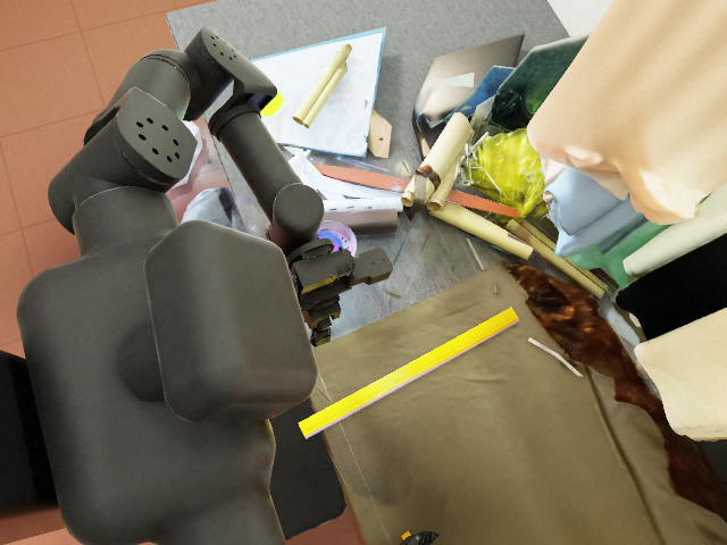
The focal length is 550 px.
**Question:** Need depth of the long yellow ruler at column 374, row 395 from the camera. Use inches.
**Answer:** 43 inches.

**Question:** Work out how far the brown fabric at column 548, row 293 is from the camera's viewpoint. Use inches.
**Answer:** 47 inches.

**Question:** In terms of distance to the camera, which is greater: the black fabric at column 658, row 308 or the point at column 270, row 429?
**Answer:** The black fabric at column 658, row 308.

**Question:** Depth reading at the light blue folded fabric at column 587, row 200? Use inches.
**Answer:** 36 inches.

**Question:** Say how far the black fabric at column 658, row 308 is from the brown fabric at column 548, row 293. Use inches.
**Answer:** 11 inches.

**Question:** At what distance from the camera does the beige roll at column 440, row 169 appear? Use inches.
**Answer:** 47 inches.

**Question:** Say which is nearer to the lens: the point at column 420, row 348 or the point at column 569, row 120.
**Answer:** The point at column 569, row 120.

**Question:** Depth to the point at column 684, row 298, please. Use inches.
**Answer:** 34 inches.

